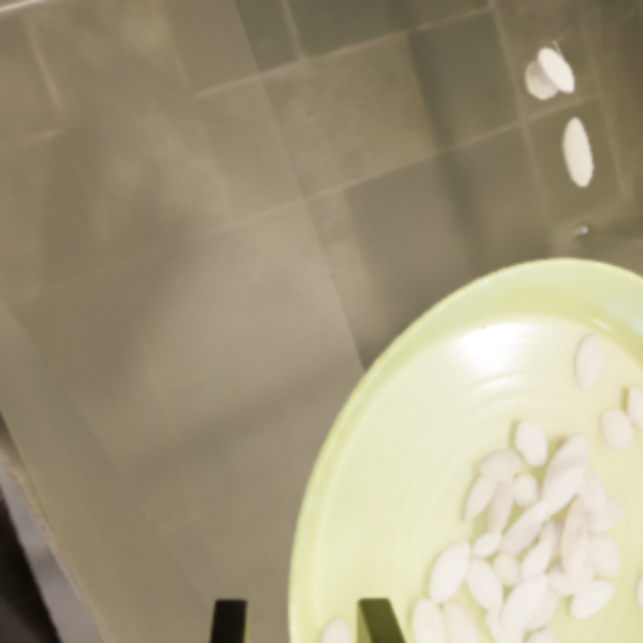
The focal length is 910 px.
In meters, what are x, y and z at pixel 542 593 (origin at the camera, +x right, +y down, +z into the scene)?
(0.070, 0.086, 0.292)

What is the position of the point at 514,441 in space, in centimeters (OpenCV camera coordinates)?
(6.0, 3.8, 28.9)

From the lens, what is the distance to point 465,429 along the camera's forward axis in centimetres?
28.2

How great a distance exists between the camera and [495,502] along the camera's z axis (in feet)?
0.93

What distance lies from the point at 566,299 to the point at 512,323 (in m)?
0.02

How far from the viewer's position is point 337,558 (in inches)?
10.23

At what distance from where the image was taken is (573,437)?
29.7cm

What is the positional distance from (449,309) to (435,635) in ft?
0.32

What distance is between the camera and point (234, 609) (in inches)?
7.27

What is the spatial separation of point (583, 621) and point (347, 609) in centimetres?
9.3

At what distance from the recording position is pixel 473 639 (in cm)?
28.0

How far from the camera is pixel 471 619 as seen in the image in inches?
11.04

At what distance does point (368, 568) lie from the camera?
0.869 feet
